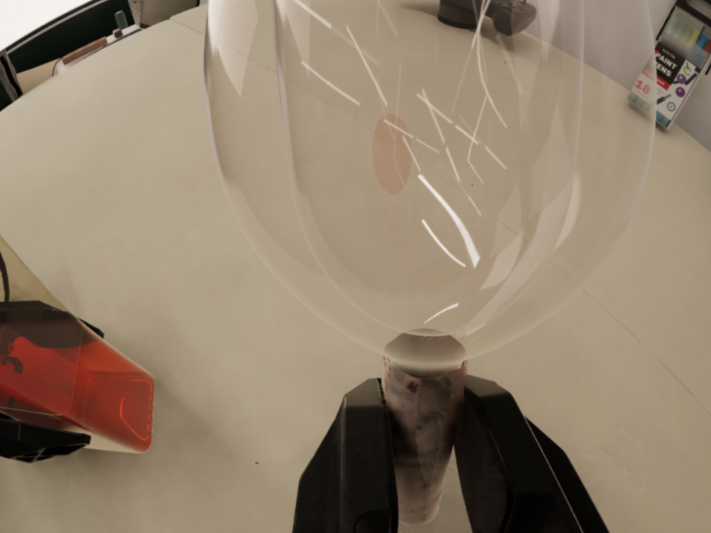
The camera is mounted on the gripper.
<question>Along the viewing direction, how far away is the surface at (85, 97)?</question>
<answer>Roughly 359 mm.</answer>
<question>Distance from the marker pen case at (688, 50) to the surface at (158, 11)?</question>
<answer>Roughly 1218 mm.</answer>
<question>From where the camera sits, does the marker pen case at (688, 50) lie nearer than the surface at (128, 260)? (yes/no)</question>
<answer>No.</answer>
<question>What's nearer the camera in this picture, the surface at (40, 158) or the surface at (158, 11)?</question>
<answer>The surface at (40, 158).</answer>
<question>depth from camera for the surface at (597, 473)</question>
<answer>Roughly 153 mm.</answer>
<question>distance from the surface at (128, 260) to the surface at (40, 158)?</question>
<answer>Roughly 224 mm.</answer>
